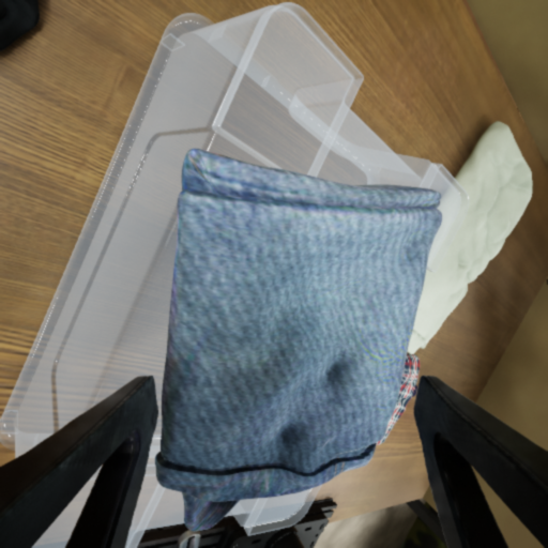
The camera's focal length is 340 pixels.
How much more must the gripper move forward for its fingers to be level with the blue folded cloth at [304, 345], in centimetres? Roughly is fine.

9

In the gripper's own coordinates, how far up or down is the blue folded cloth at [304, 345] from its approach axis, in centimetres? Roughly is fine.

down by 6

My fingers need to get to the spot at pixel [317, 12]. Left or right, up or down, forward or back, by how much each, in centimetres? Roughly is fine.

right by 3, then up by 14, then forward by 32

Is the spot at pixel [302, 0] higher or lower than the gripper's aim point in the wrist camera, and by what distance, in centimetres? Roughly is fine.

up by 15

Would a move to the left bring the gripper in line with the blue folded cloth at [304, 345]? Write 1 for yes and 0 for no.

0

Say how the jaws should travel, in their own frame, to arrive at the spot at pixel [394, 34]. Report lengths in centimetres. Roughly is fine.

right by 12, then up by 13, then forward by 38

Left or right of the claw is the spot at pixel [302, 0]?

right

